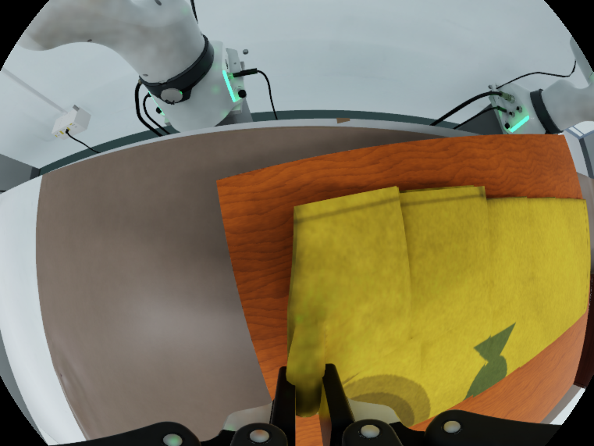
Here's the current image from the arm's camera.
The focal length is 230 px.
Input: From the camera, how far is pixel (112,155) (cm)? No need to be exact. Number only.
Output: 26
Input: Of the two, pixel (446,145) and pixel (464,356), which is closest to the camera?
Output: pixel (464,356)
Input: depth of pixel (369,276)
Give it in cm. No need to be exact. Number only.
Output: 10
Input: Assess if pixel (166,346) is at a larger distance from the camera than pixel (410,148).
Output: Yes.
